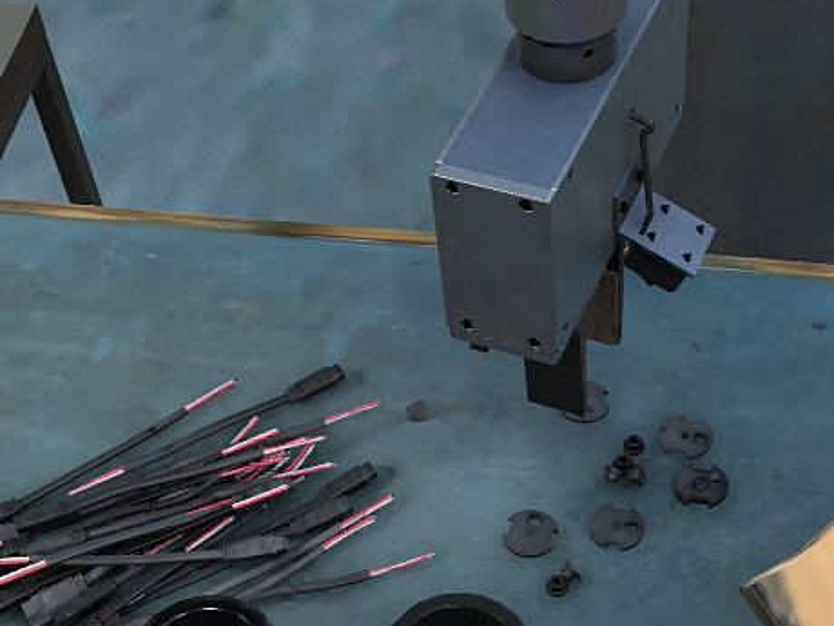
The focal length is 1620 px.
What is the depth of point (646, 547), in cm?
69.3
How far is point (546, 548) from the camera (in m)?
0.693
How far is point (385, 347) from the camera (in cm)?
77.3
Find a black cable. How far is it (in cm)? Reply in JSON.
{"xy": [200, 519], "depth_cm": 70.1}
